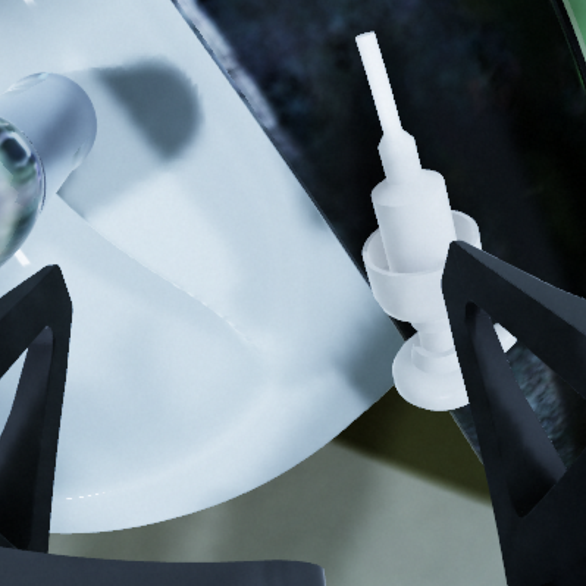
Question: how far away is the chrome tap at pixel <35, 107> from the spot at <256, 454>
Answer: 11.0 in.

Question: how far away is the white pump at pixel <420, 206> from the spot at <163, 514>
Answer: 13.6 in.

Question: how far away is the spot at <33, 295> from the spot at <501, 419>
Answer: 3.9 in.

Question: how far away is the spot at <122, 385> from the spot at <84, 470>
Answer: 3.1 in.

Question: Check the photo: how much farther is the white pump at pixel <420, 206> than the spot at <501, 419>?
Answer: 2.2 in.

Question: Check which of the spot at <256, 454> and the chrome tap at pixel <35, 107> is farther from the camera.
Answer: The spot at <256, 454>.

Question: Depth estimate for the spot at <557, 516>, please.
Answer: 3.1 in.

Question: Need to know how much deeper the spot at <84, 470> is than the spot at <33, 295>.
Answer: 11.4 in.

